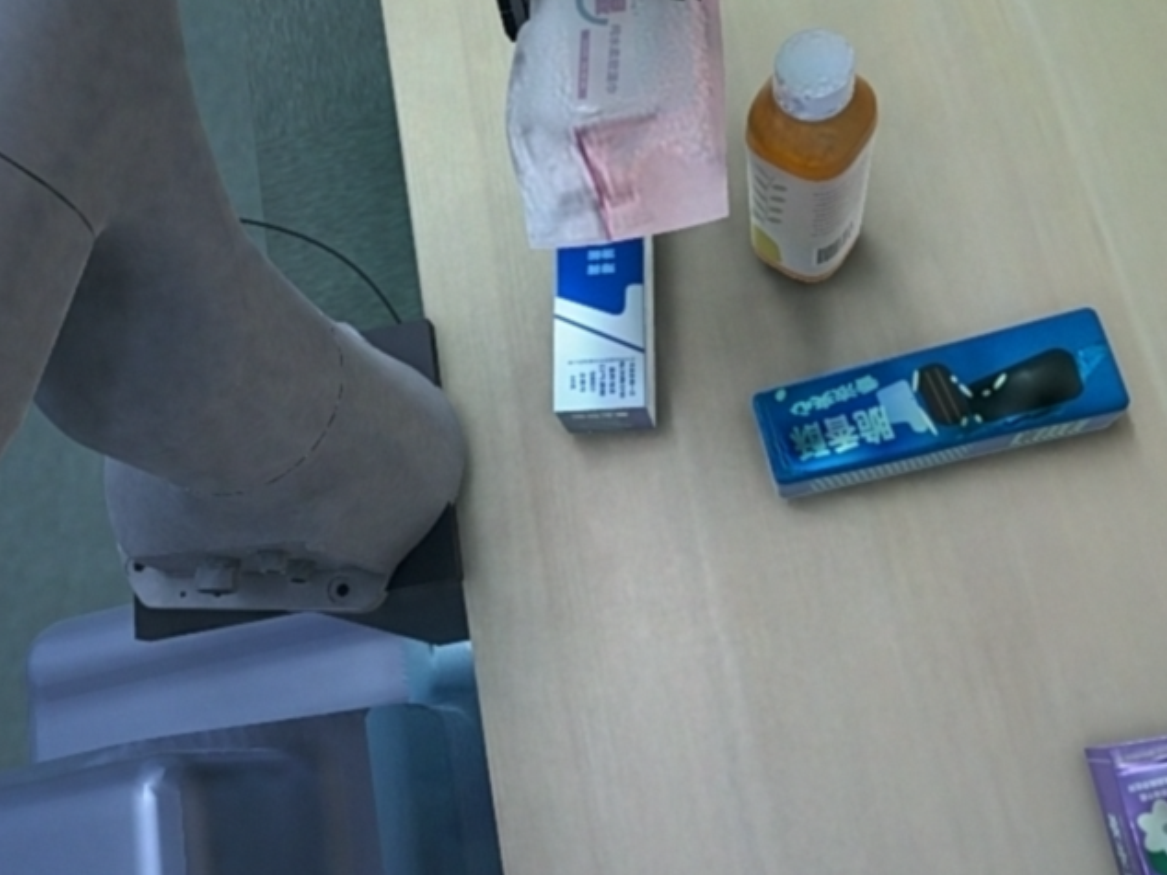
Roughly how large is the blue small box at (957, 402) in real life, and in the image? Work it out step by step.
Actual size ≈ 19.9 cm
Opposite edges: (765, 452), (1115, 361)
Size in the image = √((1115 - 765)² + (452 - 361)²) = 362 px
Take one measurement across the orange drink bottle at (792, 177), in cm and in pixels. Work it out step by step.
Actual size ≈ 6.6 cm
Opposite edges: (749, 178), (868, 176)
Size in the image = √((868 - 749)² + (178 - 176)²) = 119 px
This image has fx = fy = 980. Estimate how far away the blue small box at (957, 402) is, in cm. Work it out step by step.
Depth = focal length × actual size / size in the image = 980 × 19.9 / 362 = 53.9 cm
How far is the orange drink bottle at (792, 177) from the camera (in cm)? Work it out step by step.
Depth = focal length × actual size / size in the image = 980 × 6.6 / 119 = 54.4 cm
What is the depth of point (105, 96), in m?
0.299
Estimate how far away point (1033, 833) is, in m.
0.526
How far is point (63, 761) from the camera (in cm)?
65.6
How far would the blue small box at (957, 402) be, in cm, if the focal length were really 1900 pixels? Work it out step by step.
Depth = focal length × actual size / size in the image = 1900 × 19.9 / 362 = 104.4 cm
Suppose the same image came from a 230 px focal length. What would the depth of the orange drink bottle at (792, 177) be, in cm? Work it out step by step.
Depth = focal length × actual size / size in the image = 230 × 6.6 / 119 = 12.8 cm
